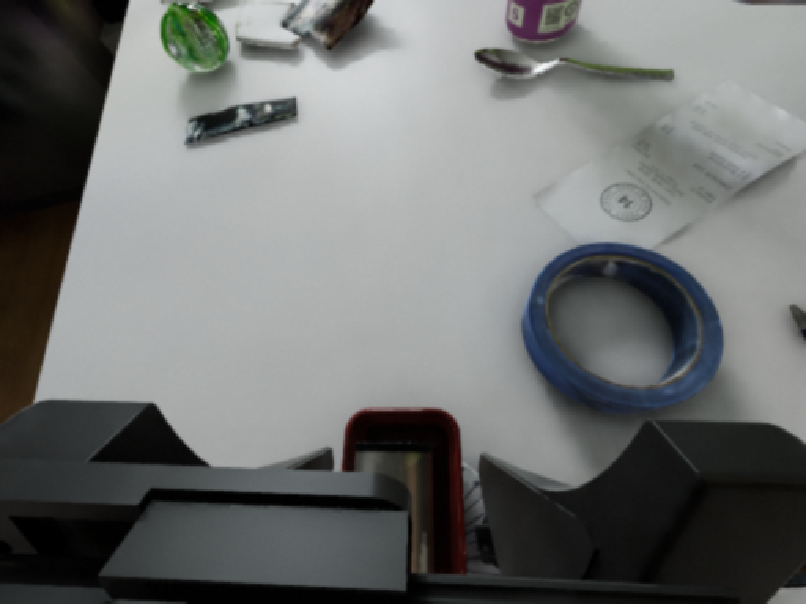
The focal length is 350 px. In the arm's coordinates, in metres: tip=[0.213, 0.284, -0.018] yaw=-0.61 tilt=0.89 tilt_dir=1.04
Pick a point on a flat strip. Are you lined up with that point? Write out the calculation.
Flat strip: at (195, 131)
Going straight down, the gripper lands at: (407, 457)
Error right in the image ≈ -0.213 m
Error up in the image ≈ 0.275 m
Image right, in the arm's axes = (cos(yaw), sin(yaw)) = (cos(-0.61), sin(-0.61)) = (0.820, -0.573)
Image up, in the arm's axes = (-sin(yaw), cos(yaw)) = (0.573, 0.820)
Move = error right × image right + error up × image up = -0.213 × (0.820, -0.573) + 0.275 × (0.573, 0.820) = (-0.017, 0.348) m
New position = tip + move = (0.213, 0.284) + (-0.017, 0.348) = (0.196, 0.632) m
Distance to move = √((-0.017)² + 0.348²) = 0.348 m
Lined up (within 0.02 m)? 0.348 ≥ 0.02, so no
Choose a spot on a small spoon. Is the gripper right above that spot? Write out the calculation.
Small spoon: at (496, 60)
Going straight down, the gripper lands at: (407, 457)
Error right in the image ≈ 0.069 m
Error up in the image ≈ 0.327 m
Image right, in the arm's axes = (cos(yaw), sin(yaw)) = (cos(-0.61), sin(-0.61)) = (0.820, -0.573)
Image up, in the arm's axes = (-sin(yaw), cos(yaw)) = (0.573, 0.820)
Move = error right × image right + error up × image up = 0.069 × (0.820, -0.573) + 0.327 × (0.573, 0.820) = (0.244, 0.229) m
New position = tip + move = (0.213, 0.284) + (0.244, 0.229) = (0.457, 0.513) m
Distance to move = √(0.244² + 0.229²) = 0.335 m
Lined up (within 0.02 m)? 0.335 ≥ 0.02, so no
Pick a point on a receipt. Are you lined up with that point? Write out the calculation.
Receipt: at (677, 189)
Going straight down, the gripper lands at: (407, 457)
Error right in the image ≈ 0.180 m
Error up in the image ≈ 0.176 m
Image right, in the arm's axes = (cos(yaw), sin(yaw)) = (cos(-0.61), sin(-0.61)) = (0.820, -0.573)
Image up, in the arm's axes = (-sin(yaw), cos(yaw)) = (0.573, 0.820)
Move = error right × image right + error up × image up = 0.180 × (0.820, -0.573) + 0.176 × (0.573, 0.820) = (0.248, 0.041) m
New position = tip + move = (0.213, 0.284) + (0.248, 0.041) = (0.461, 0.325) m
Distance to move = √(0.248² + 0.041²) = 0.251 m
Lined up (within 0.02 m)? 0.251 ≥ 0.02, so no
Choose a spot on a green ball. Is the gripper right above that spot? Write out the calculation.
Green ball: at (205, 52)
Going straight down, the gripper lands at: (407, 457)
Error right in the image ≈ -0.214 m
Error up in the image ≈ 0.362 m
Image right, in the arm's axes = (cos(yaw), sin(yaw)) = (cos(-0.61), sin(-0.61)) = (0.820, -0.573)
Image up, in the arm's axes = (-sin(yaw), cos(yaw)) = (0.573, 0.820)
Move = error right × image right + error up × image up = -0.214 × (0.820, -0.573) + 0.362 × (0.573, 0.820) = (0.032, 0.419) m
New position = tip + move = (0.213, 0.284) + (0.032, 0.419) = (0.245, 0.703) m
Distance to move = √(0.032² + 0.419²) = 0.420 m
Lined up (within 0.02 m)? 0.420 ≥ 0.02, so no
